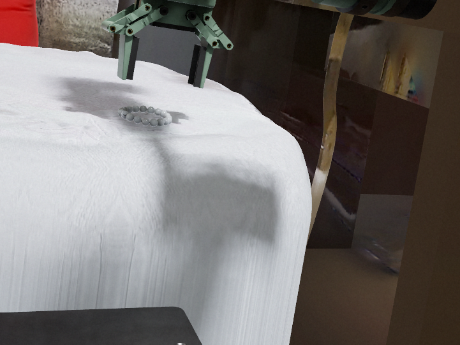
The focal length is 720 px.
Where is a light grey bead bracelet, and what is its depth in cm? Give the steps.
Position in the image: (164, 115)
Edges: (118, 111), (172, 119)
Size in the image = √((172 - 118)² + (119 - 111)²) = 55 px
Actual size ≈ 6.5 cm
Distance = focal length × actual size / size in the image = 720 × 6.5 / 55 = 85.1 cm
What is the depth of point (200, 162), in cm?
79.3
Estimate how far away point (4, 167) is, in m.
0.69
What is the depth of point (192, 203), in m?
0.76
